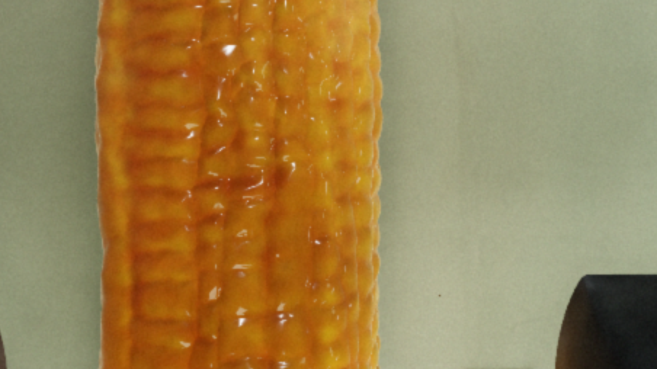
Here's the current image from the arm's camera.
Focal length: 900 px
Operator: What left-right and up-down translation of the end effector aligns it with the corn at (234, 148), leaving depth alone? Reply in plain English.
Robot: Lining the jaws up with the corn at (234, 148) requires a translation of 0.6 centimeters to the left and 1.8 centimeters up.
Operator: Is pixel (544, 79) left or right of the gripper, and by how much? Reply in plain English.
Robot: With respect to the gripper tips, the lateral displacement of pixel (544, 79) is 4.3 centimeters to the right.
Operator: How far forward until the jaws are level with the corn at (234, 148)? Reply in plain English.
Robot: Depth-wise, along the approach, the corn at (234, 148) lies in front of the fingers by 1.5 centimeters.
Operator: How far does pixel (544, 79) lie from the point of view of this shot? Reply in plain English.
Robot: Pixel (544, 79) is at a depth of 14.7 centimeters.
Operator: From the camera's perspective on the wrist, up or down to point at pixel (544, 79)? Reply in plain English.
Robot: To be aimed dead at pixel (544, 79), I should move in my camera view up.
